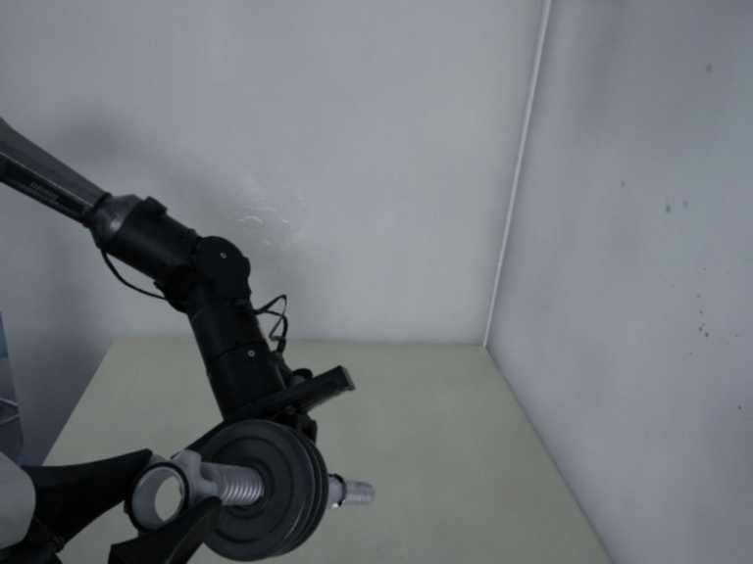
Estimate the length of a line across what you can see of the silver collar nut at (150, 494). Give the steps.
True size ≈ 4.6 cm
Endpoints: (123, 509), (199, 467)
Size in pixels = √((199 − 123)² + (509 − 467)²) = 87 px
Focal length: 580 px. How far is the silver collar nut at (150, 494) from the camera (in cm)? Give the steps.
Distance from the camera = focal length × true size ÷ size in pixels = 580 × 4.6 ÷ 87 = 30.7 cm
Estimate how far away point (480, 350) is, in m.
1.130
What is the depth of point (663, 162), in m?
0.616
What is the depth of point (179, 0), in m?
0.853
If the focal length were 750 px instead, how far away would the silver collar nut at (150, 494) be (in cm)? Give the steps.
Distance from the camera = focal length × true size ÷ size in pixels = 750 × 4.6 ÷ 87 = 39.7 cm
